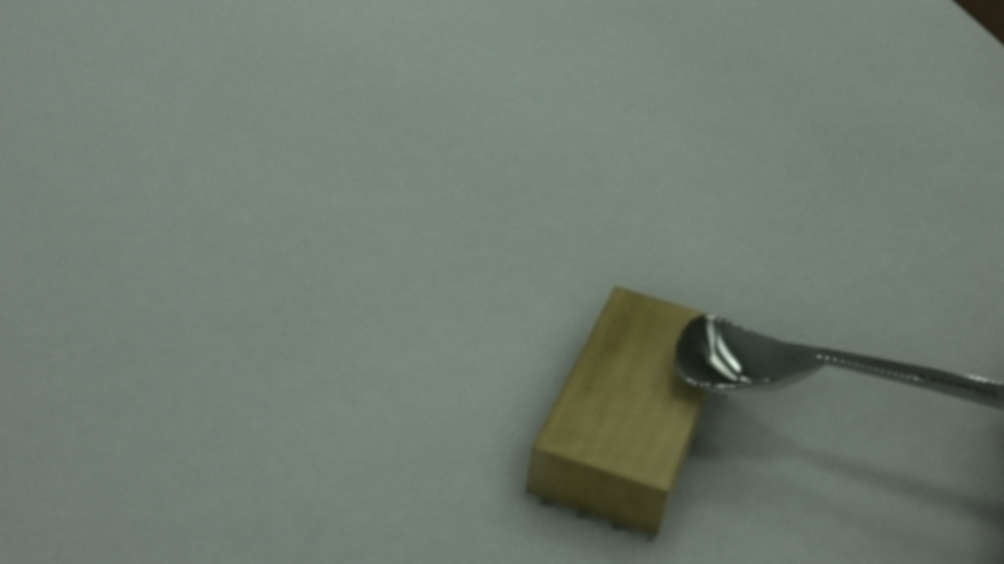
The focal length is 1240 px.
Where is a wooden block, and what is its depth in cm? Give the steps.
Position in the image: (626, 479)
Edge pixels: (564, 383), (695, 430)
Apparent span = sqrt((695 - 564)**2 + (430 - 383)**2) = 139 px
Real span ~ 2.9 cm
Depth = focal length * real span / apparent span = 1240 * 2.9 / 139 = 25.9 cm
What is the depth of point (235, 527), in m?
0.235
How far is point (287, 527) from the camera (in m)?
0.237
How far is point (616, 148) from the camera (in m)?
0.368
